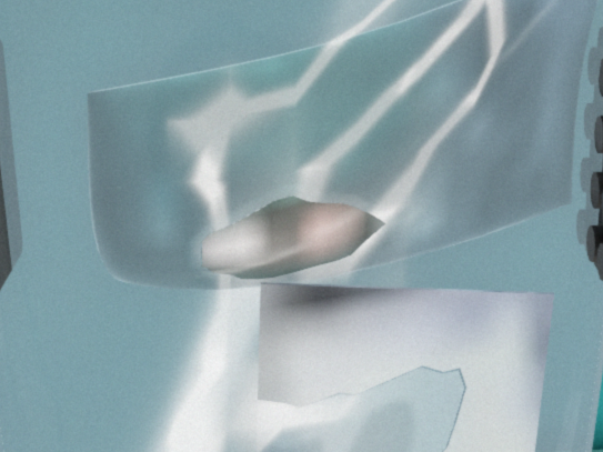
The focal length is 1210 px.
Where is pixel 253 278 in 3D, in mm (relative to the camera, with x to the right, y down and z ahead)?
(-4, 4, 104)

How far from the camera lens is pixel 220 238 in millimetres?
103

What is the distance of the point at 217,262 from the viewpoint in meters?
0.104

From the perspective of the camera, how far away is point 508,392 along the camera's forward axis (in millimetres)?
108

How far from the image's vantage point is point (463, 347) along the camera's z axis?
10.6cm

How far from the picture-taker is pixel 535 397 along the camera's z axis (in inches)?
4.26

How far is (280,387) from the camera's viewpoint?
0.354ft

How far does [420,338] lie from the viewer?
0.348 feet

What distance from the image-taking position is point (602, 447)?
0.488 feet

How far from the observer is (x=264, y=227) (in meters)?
0.103
